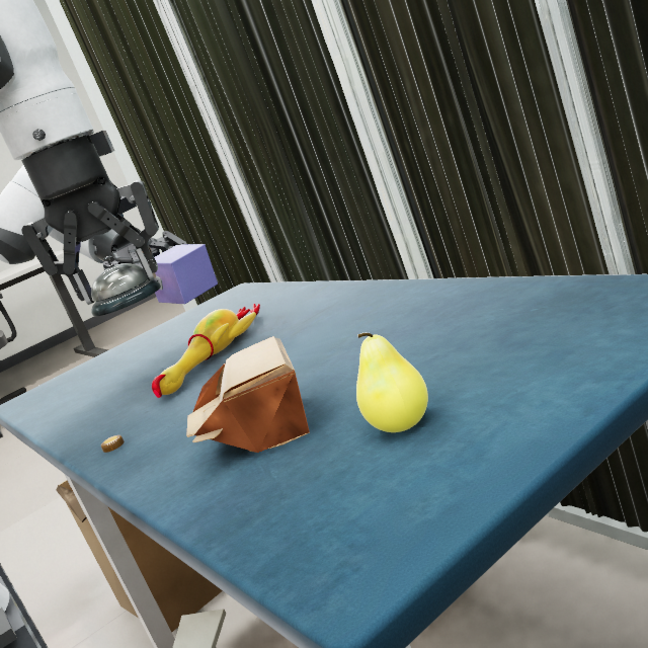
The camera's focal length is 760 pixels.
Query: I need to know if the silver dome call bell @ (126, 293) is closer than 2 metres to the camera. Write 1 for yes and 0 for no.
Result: 1
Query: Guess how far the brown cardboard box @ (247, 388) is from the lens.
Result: 0.81 metres.
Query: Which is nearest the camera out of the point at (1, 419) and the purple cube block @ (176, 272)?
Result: The purple cube block @ (176, 272).
